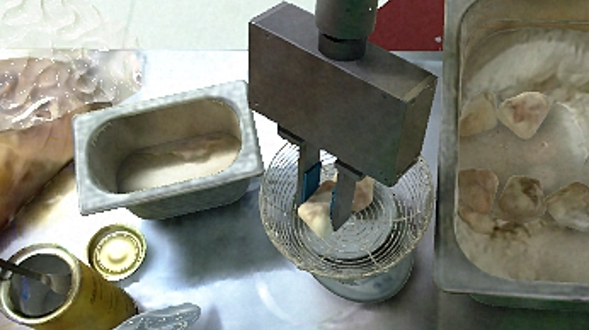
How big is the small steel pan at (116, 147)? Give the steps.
Physical size ~ 17.9 cm
Edge pixels: (74, 176), (258, 136)
Apparent size = sqrt((258 - 74)**2 + (176 - 136)**2) = 188 px
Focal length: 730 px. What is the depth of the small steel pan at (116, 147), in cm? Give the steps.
Distance from the camera = focal length * physical size / apparent size = 730 * 17.9 / 188 = 69.5 cm
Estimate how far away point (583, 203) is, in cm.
70.5
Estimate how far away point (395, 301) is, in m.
0.739
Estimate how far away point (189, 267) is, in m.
0.759
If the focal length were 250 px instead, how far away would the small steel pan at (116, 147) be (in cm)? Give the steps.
Distance from the camera = focal length * physical size / apparent size = 250 * 17.9 / 188 = 23.8 cm
